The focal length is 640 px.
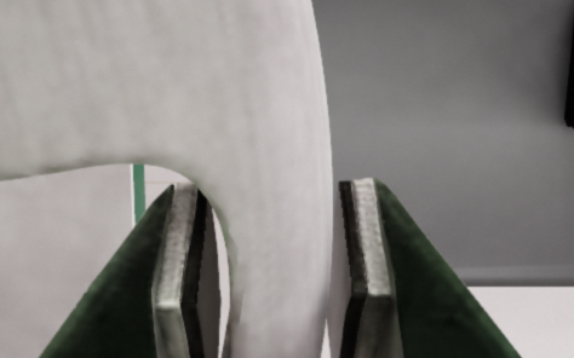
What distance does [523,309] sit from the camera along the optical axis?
1.105 m

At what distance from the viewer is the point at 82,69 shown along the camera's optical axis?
0.217 ft

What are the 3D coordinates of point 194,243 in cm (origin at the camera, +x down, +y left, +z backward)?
(0.8, 1.2, -8.1)

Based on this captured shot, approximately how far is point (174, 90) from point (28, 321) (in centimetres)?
12.1

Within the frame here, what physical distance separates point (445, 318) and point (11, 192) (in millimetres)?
122

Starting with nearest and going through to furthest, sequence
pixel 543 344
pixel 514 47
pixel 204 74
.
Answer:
pixel 204 74, pixel 514 47, pixel 543 344

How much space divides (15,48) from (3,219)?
105 mm

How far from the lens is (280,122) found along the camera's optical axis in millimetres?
70

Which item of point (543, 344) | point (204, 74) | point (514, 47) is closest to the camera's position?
point (204, 74)

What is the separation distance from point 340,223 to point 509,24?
0.711 m

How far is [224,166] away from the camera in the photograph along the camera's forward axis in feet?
0.228

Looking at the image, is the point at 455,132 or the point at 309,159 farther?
the point at 455,132

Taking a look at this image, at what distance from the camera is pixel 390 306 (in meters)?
0.079

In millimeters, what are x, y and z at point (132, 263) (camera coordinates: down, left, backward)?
(10, 18, -75)

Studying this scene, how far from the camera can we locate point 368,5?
0.721m

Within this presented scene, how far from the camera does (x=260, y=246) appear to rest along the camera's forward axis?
2.86 inches

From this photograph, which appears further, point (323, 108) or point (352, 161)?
point (352, 161)

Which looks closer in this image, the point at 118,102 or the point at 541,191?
the point at 118,102

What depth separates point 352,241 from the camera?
84 millimetres

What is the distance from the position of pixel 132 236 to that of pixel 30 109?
0.021 meters

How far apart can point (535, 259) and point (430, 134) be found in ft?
0.686

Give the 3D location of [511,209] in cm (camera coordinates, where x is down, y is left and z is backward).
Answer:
(3.7, -27.2, -78.4)

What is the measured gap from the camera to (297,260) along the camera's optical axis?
7.5cm
